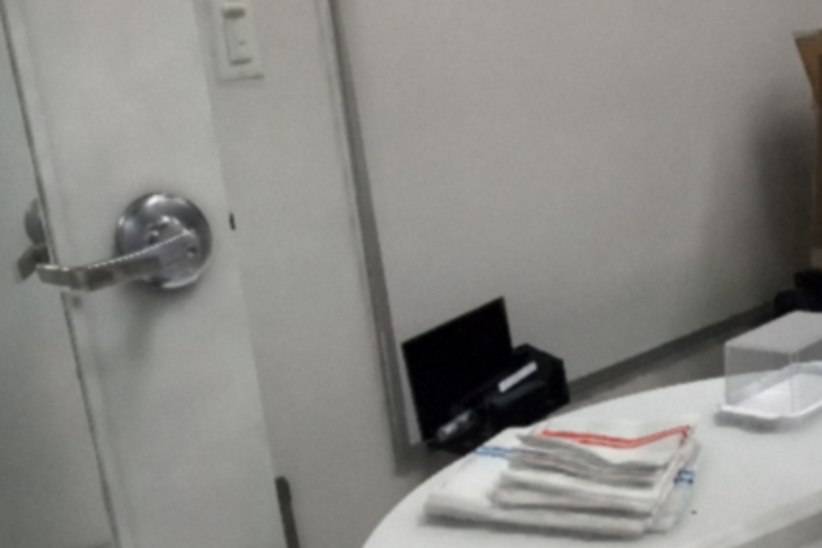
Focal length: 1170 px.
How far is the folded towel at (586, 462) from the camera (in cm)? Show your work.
True span ≈ 15.1 cm
Endpoints: (509, 462), (685, 462)
Span in pixels = 685 - 509 = 176 px
Depth = focal length * true span / span in pixels = 1170 * 15.1 / 176 = 100.4 cm
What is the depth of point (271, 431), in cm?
156.1
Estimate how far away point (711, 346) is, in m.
2.107
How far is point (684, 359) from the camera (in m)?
2.066
